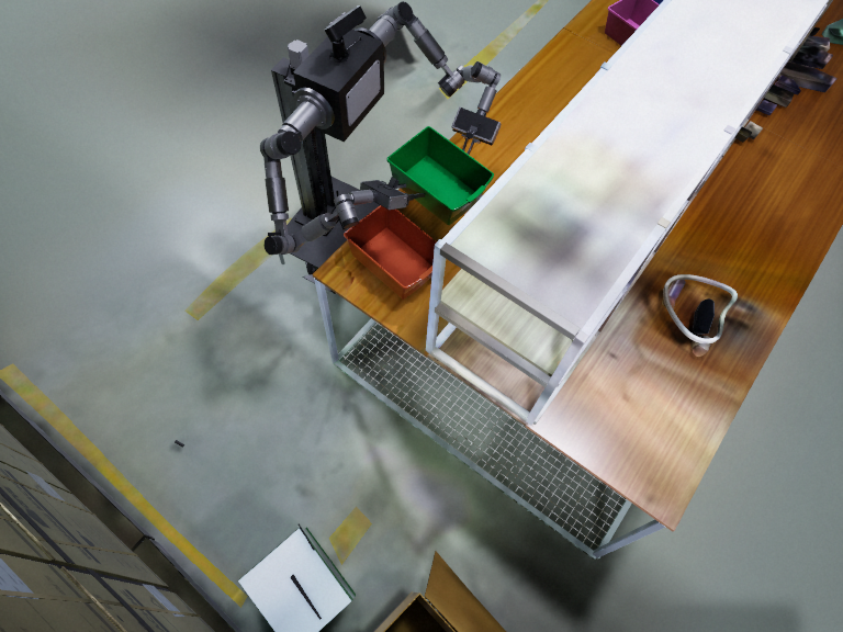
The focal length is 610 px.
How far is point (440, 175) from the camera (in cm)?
230.7
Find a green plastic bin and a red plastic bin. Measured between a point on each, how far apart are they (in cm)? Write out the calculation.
Green plastic bin: pixel (427, 157), depth ≈ 234.3 cm
Red plastic bin: pixel (377, 243), depth ≈ 236.8 cm
Offset in the image plane ≈ 37.8 cm
Depth offset = 236.8 - 234.3 = 2.5 cm
Total distance = √(offset in the image plane² + depth offset²) = √(37.8² + 2.5²) = 37.9 cm
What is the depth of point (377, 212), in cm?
228.9
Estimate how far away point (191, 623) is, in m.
2.168
